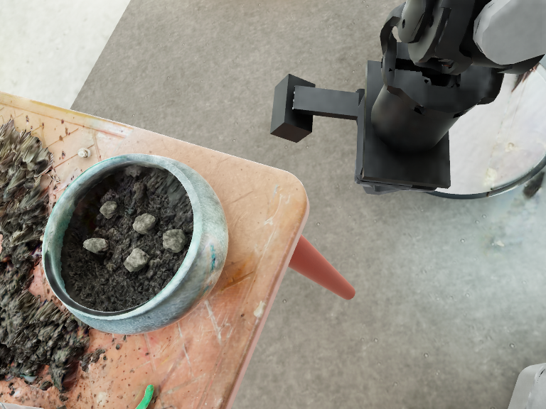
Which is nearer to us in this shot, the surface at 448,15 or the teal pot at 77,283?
The surface at 448,15 sits closer.
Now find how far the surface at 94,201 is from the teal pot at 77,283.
That's roughly 12.2 centimeters.
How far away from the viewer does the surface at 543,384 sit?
It's roughly 91.4 centimeters from the lens.
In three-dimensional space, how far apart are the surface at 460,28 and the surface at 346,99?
Estimated: 12.8 centimeters.
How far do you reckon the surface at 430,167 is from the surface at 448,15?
About 14.6 centimeters apart.
